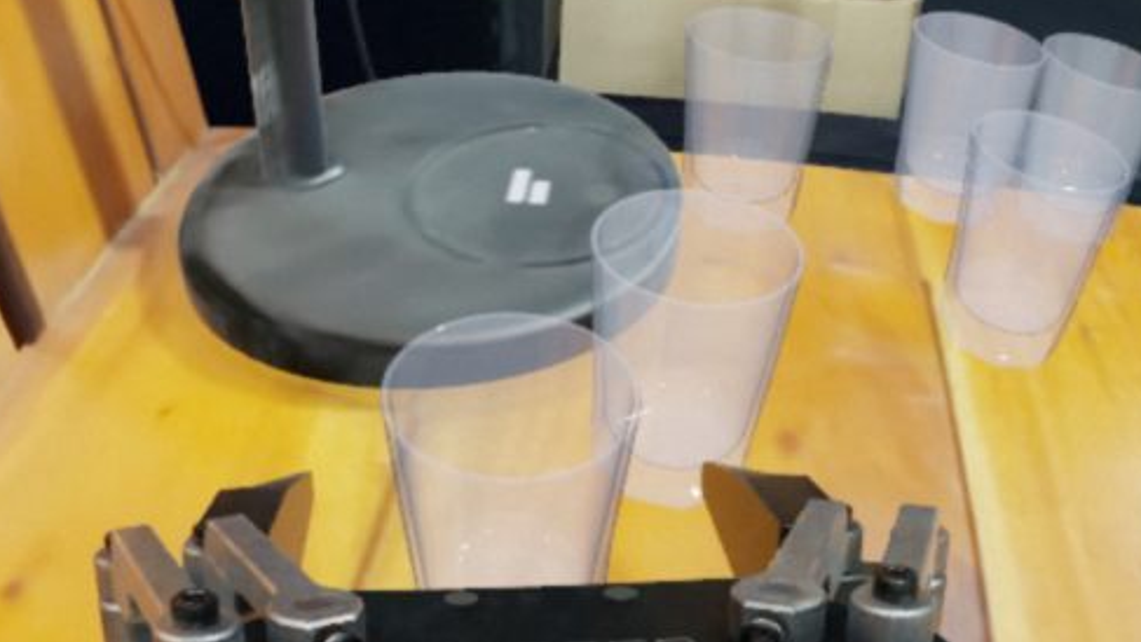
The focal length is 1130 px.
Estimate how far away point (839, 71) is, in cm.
46.3
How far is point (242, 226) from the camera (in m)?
0.358
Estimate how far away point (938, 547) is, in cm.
15.4
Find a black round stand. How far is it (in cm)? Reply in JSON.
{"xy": [397, 235], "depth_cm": 34.7}
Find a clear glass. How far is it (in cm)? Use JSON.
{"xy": [732, 69], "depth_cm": 34.6}
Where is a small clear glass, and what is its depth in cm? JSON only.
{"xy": [472, 444], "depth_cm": 25.5}
